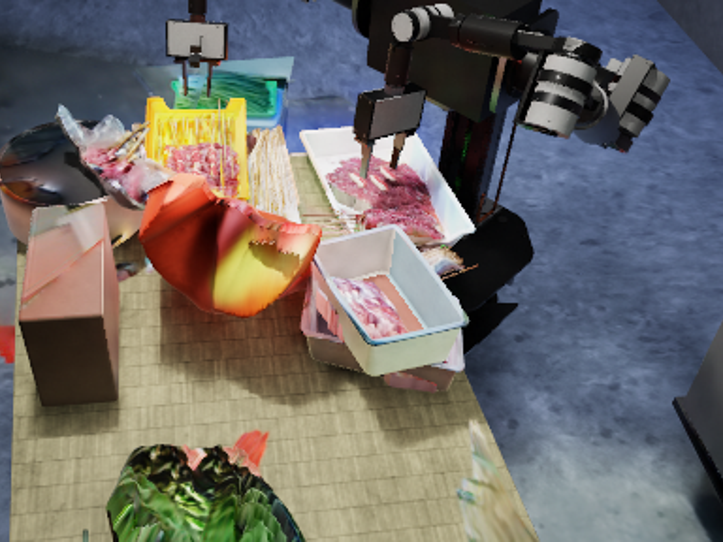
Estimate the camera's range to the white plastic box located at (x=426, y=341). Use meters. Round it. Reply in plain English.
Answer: Its depth is about 1.4 meters.
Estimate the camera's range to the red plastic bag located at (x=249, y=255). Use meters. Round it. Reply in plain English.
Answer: Its depth is about 1.4 meters.
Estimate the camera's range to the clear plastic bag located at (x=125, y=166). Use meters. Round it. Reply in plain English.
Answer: Its depth is about 1.6 meters.
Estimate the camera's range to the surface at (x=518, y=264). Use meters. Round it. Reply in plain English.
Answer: Its depth is about 2.4 meters.
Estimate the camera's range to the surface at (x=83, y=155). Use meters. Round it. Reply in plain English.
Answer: Its depth is about 1.6 meters.
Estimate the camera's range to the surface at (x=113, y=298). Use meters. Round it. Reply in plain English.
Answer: Its depth is about 1.5 meters.
